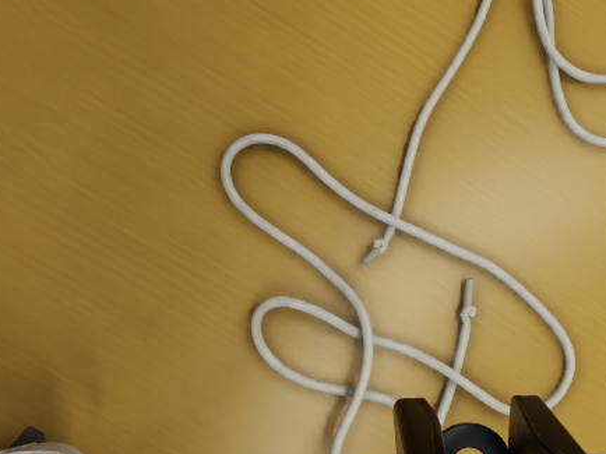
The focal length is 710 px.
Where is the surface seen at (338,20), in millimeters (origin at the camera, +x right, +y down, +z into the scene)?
(24, -134, 479)

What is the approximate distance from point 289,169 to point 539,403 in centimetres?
32.5

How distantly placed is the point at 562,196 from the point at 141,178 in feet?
0.905

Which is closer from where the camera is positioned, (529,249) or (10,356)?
(10,356)

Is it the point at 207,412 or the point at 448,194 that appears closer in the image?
the point at 207,412

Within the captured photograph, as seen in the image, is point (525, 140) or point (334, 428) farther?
point (525, 140)

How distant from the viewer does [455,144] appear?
1.557 ft

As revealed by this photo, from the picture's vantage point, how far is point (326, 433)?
44.2cm

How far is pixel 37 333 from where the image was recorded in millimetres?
436

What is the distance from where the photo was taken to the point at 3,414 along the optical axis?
42.8 cm

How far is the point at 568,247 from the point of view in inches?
18.58

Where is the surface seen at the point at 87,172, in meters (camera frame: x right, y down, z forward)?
(-0.134, -0.033, 0.452)

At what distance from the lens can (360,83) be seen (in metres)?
0.475

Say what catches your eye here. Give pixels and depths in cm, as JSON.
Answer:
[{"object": "white string", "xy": [444, 405], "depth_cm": 44.0}]

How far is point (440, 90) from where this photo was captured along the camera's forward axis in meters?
0.471

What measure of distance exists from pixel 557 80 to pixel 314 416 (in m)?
0.274

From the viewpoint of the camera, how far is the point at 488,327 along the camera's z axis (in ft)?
1.510

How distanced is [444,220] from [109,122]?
0.223 m
